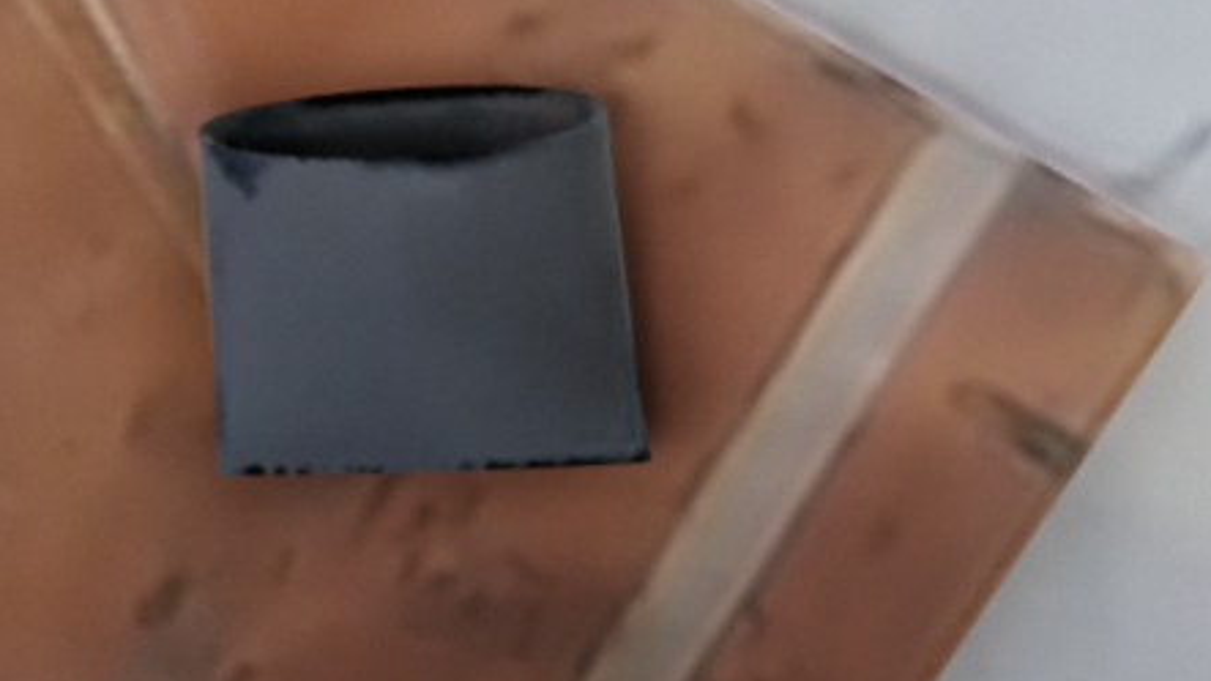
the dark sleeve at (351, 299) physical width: 3.7 cm.
